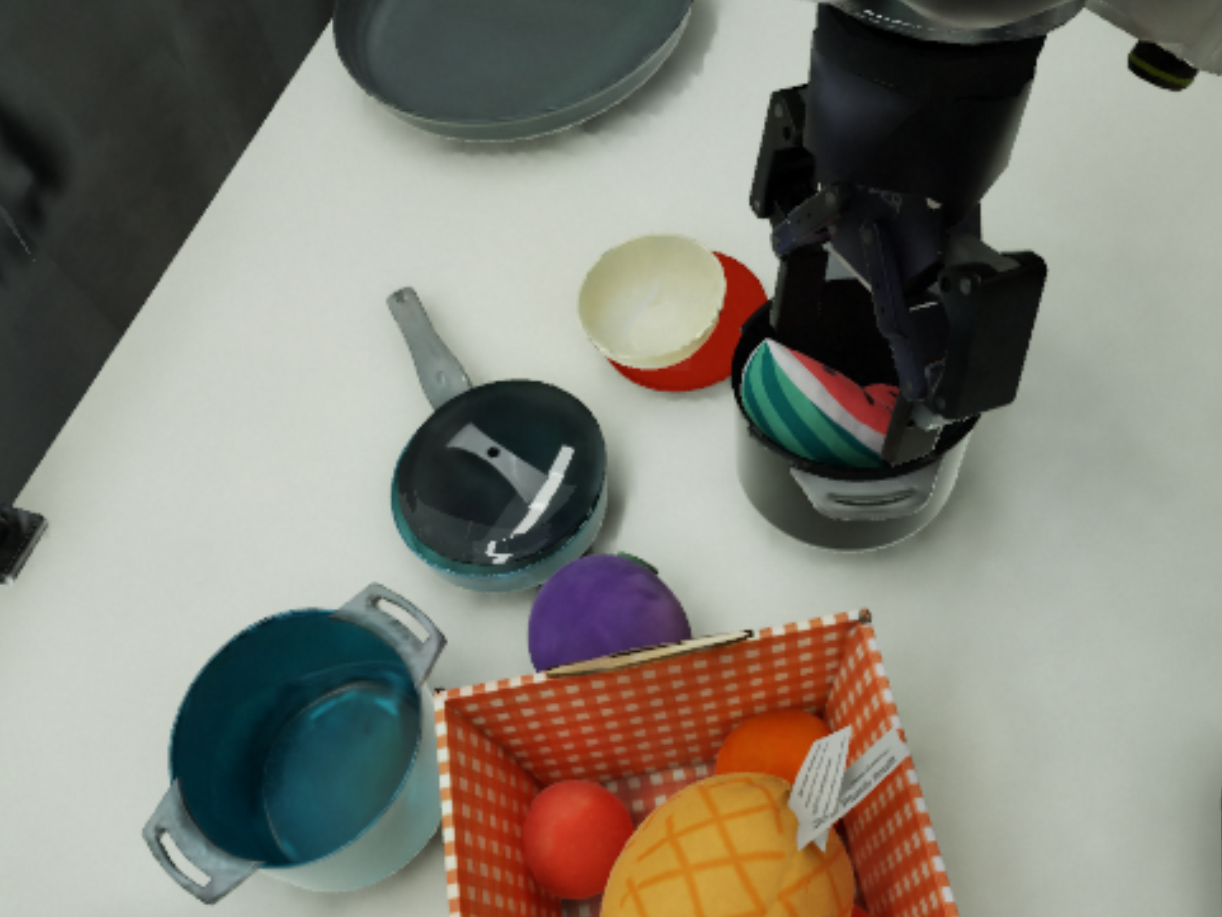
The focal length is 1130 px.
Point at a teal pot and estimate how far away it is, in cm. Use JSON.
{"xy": [323, 727], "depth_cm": 56.7}
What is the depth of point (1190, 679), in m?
0.509
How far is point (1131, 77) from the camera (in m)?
0.675
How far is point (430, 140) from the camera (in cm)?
74.9
